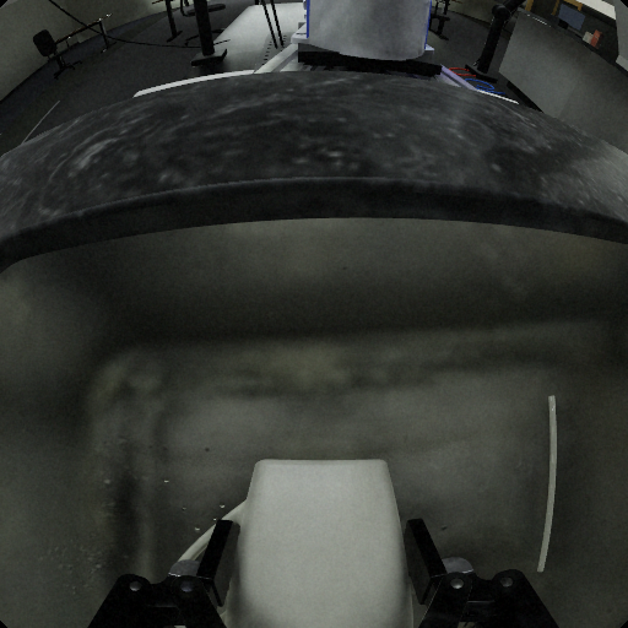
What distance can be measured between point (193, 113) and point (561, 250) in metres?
0.172

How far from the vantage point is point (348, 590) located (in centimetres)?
7.7

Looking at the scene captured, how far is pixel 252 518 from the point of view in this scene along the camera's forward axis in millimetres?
99

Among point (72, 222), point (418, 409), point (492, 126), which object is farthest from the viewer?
point (418, 409)

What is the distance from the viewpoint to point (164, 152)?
7.8cm

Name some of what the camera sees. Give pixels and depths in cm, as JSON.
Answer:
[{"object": "thin whitish strip", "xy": [553, 482], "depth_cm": 15.7}]

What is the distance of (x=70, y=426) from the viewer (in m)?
0.134

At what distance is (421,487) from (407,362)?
8.7 cm

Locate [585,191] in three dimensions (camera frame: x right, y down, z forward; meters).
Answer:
(0.111, -0.050, 0.081)

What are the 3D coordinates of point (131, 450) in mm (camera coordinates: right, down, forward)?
(-124, 93, 165)

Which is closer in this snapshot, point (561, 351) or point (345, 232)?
point (345, 232)

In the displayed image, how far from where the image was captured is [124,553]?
0.425ft

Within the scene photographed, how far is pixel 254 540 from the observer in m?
0.092

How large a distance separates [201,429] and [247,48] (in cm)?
65.9

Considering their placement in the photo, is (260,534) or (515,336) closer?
(260,534)

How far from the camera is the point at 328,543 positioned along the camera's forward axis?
0.294ft

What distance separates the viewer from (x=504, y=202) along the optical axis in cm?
7.6

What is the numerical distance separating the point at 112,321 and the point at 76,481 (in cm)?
10.7
